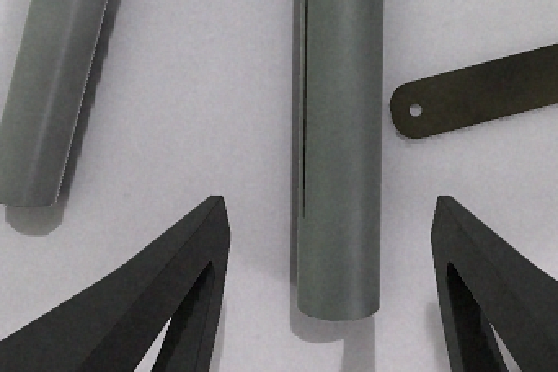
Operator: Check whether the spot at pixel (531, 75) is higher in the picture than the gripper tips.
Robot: yes
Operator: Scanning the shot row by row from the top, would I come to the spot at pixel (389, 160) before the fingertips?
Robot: yes
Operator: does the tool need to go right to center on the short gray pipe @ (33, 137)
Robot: no
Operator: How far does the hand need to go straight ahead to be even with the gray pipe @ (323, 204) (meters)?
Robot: 0.02 m
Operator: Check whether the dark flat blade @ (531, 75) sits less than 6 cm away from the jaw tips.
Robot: no
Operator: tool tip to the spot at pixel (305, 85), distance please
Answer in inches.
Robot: 2 in
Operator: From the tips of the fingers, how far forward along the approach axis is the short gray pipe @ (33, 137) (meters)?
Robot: 0.04 m
